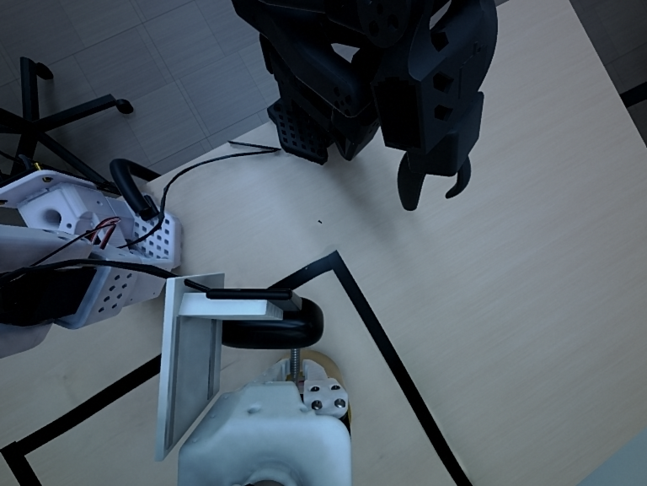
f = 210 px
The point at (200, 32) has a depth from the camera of 976 millimeters.
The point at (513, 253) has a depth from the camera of 268 millimeters.
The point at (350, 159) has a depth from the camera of 221 millimeters.
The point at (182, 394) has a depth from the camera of 81 millimeters.
